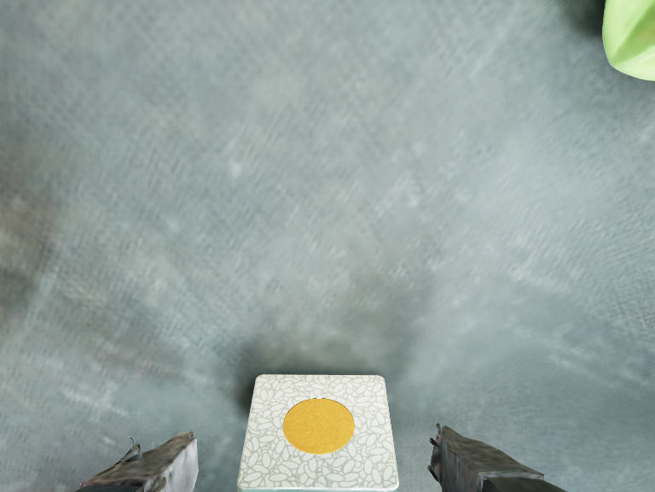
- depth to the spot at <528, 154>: 11.4 centimetres
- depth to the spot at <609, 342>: 13.9 centimetres
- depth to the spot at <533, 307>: 13.3 centimetres
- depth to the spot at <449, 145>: 11.3 centimetres
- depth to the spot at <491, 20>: 10.1 centimetres
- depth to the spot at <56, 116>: 11.0 centimetres
